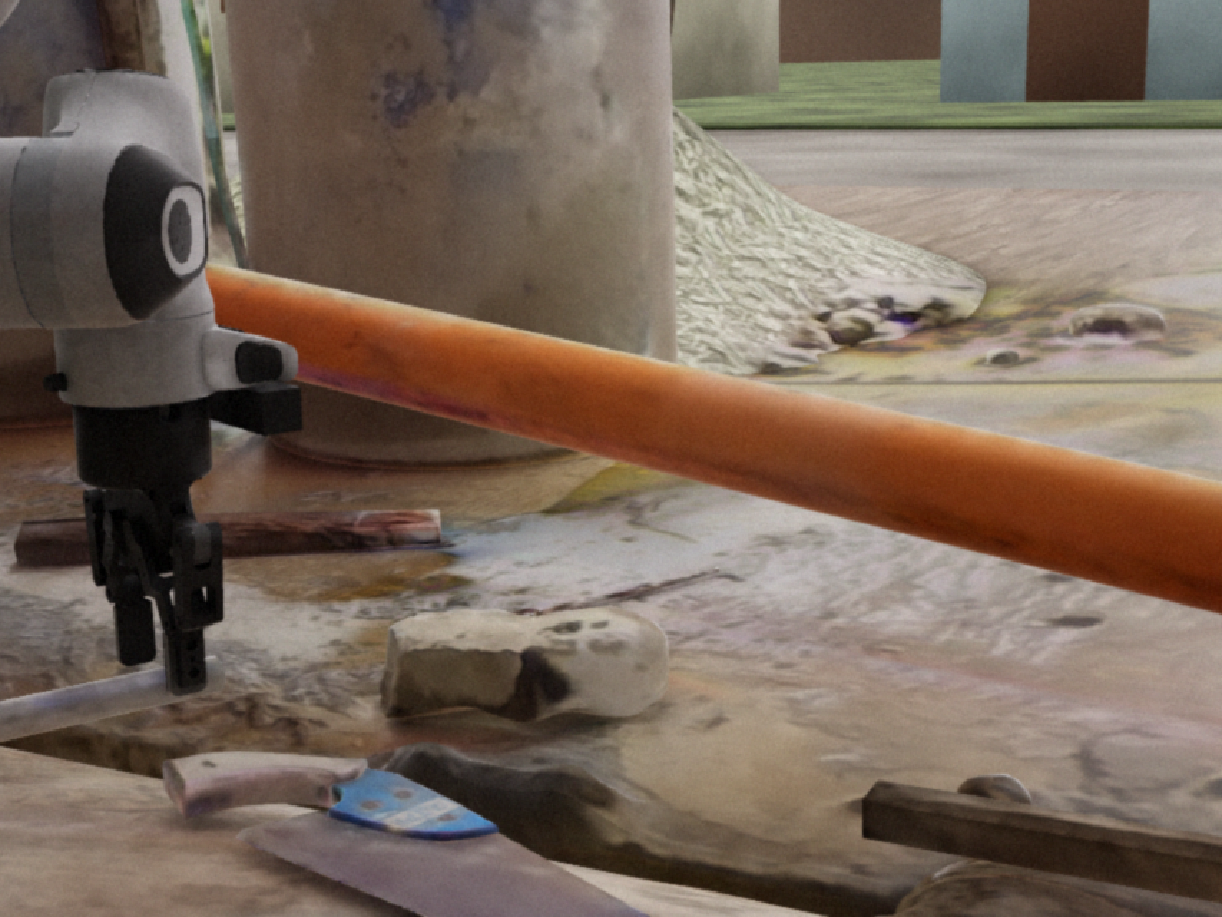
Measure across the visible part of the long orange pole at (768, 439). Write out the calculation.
True size: about 8.1 cm
Endpoints: (755, 495), (782, 387)
Size in pixels = sqrt((782 - 755)^2 + (495 - 387)^2) = 111 px
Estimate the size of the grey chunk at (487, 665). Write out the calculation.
True size: about 23.7 cm
Endpoints: (384, 668), (668, 662)
Size in pixels = sqrt((668 - 384)^2 + (668 - 662)^2) = 284 px
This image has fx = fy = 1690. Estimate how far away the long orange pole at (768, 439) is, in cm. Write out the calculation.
Depth = focal length * true size / size in pixels = 1690 * 8.1 / 111 = 123.3 cm
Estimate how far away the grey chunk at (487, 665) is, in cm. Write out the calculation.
Depth = focal length * true size / size in pixels = 1690 * 23.7 / 284 = 141.0 cm
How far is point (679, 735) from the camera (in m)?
1.319
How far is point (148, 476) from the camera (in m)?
0.935
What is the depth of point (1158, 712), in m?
1.308
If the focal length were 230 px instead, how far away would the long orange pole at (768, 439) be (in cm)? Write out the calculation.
Depth = focal length * true size / size in pixels = 230 * 8.1 / 111 = 16.8 cm
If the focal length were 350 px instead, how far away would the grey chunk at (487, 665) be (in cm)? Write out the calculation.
Depth = focal length * true size / size in pixels = 350 * 23.7 / 284 = 29.2 cm
